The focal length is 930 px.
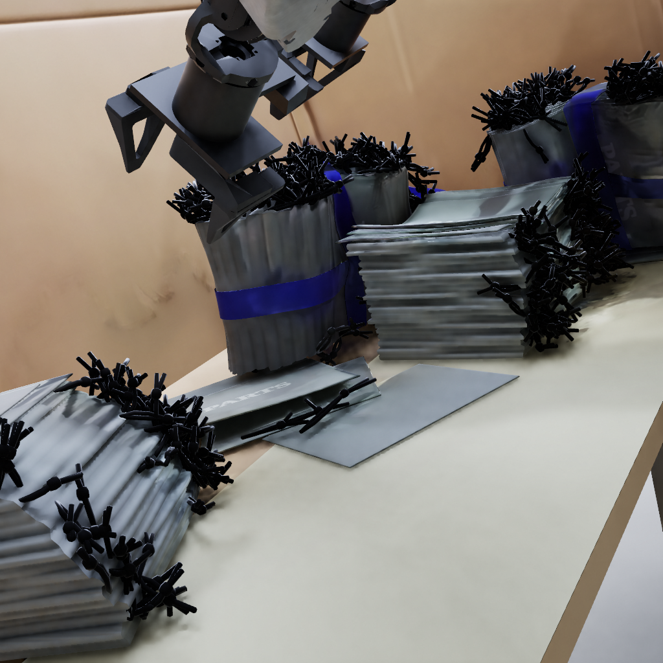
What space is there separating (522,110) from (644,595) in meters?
1.026

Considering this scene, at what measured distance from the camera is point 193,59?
63.3cm

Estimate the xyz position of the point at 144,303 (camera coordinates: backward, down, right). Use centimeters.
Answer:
(-110.1, -3.3, -22.1)

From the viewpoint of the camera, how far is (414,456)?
0.721 meters

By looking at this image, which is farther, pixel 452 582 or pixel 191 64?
pixel 191 64

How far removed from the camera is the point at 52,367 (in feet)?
3.195

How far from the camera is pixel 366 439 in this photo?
0.773 metres

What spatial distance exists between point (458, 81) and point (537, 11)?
0.463 ft

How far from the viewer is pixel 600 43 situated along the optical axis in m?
1.186

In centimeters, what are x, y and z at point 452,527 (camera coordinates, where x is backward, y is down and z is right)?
(-60.1, 12.6, 7.8)

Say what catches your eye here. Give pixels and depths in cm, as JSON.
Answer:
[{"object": "printed flat bag", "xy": [288, 382], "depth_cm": 93.7}, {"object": "single flat bag", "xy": [430, 393], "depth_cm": 83.5}, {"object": "grey bags", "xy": [115, 518], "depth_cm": 60.3}]

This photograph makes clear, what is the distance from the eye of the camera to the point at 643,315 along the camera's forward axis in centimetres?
88.6

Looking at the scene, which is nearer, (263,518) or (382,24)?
(263,518)

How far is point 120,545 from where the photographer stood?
55.9cm

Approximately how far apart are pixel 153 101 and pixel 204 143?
0.050 metres

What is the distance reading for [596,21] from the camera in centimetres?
117.9

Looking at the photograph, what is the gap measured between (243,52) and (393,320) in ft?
1.154

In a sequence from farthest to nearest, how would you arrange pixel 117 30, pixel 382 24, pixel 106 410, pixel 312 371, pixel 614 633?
pixel 614 633
pixel 382 24
pixel 117 30
pixel 312 371
pixel 106 410
